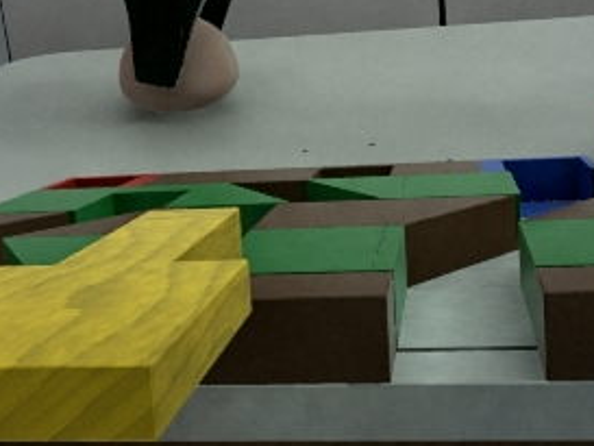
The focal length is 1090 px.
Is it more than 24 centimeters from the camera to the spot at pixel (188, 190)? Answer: yes
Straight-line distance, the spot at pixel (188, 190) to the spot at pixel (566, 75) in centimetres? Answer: 35.7
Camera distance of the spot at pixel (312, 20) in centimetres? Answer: 81.7
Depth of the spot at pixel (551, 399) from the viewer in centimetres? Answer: 17.2
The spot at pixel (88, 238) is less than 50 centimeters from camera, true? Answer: yes
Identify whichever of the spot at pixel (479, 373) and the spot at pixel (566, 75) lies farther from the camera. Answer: spot at pixel (566, 75)
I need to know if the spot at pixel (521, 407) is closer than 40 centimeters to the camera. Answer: yes
